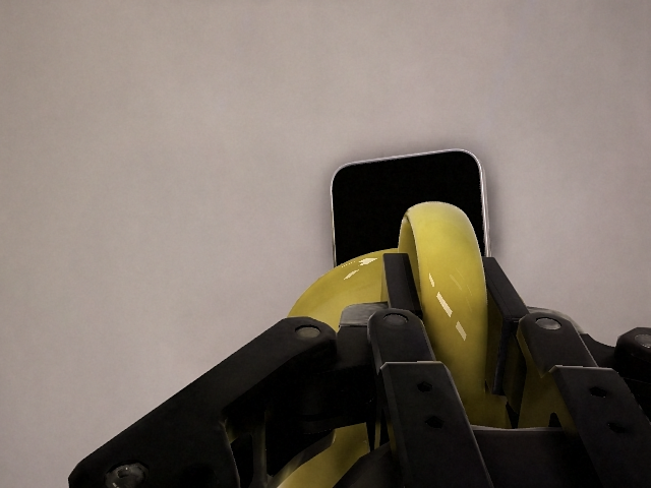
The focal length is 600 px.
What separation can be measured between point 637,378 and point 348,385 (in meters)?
0.057

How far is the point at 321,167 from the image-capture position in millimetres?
304

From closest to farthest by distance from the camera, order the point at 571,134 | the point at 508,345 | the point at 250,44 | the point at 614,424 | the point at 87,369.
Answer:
the point at 614,424, the point at 508,345, the point at 571,134, the point at 250,44, the point at 87,369

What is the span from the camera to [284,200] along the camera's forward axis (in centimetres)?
31.1

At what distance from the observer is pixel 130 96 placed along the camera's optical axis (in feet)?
1.148

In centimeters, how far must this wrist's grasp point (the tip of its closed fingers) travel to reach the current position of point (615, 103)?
14.4

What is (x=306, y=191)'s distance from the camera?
306 millimetres

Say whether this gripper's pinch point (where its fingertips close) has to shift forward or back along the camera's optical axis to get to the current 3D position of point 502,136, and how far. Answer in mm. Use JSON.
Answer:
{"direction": "forward", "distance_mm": 100}

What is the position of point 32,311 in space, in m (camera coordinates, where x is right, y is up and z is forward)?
(-0.181, -0.042, 0.370)

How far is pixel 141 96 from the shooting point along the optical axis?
347mm

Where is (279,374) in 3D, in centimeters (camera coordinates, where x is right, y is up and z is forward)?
(-0.8, -2.4, 10.9)

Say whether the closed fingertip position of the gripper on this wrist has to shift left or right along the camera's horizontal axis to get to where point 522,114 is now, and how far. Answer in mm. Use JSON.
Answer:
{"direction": "right", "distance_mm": 57}

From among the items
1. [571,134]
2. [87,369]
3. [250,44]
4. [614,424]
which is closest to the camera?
[614,424]

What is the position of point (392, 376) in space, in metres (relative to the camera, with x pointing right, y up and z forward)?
(0.011, -0.022, 0.100)

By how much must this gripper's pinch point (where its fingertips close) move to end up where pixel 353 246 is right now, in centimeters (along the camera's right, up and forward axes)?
(-1.8, 1.1, 11.2)

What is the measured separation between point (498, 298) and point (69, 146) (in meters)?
0.305

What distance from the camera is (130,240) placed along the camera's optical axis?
0.345 m

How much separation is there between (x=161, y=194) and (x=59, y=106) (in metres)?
0.096

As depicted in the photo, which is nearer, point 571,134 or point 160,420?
point 160,420

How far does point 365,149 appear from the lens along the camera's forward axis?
296mm

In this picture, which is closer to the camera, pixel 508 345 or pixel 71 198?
pixel 508 345

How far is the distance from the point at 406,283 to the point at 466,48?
171 millimetres

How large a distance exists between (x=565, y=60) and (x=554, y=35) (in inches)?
0.50

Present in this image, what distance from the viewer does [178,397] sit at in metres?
0.101

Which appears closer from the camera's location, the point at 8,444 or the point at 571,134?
the point at 571,134

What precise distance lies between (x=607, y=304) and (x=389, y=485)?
0.656 feet

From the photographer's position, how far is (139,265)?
34.2 cm
